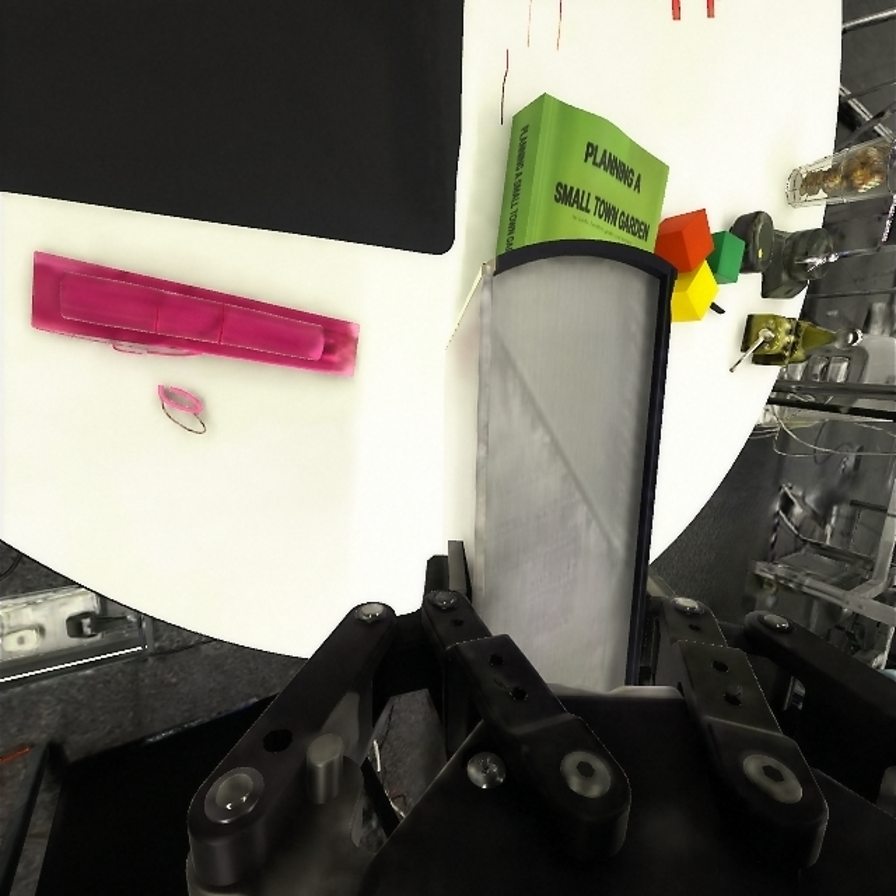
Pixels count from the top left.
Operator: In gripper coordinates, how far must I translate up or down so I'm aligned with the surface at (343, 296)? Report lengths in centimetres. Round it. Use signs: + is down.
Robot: -12
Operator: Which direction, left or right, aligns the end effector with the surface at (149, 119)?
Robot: left
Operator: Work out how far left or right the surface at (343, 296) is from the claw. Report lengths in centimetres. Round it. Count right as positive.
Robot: -11
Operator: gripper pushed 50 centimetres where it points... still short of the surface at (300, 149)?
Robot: no
